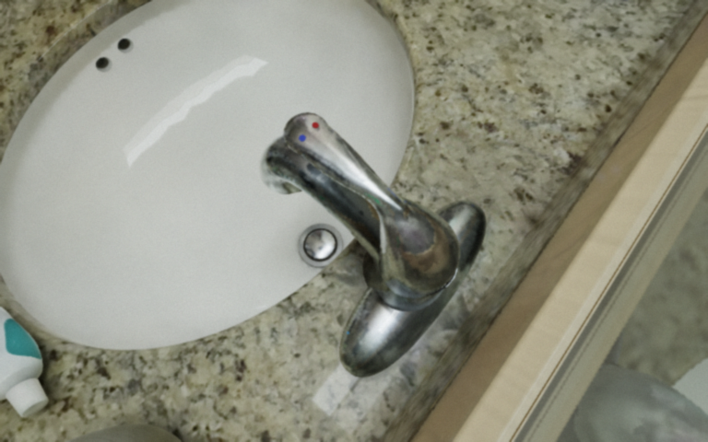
closest to lens, the faucet located at (427, 250) or the spot at (456, 181): The faucet located at (427, 250).
line length the faucet located at (427, 250) to the spot at (693, 2): 416 mm.
camera proximity the spot at (254, 168) vs the spot at (308, 395): The spot at (308, 395).
Euclidean distance the spot at (254, 168) to the spot at (456, 181): 267 mm.
camera range to the spot at (693, 2): 383 mm.
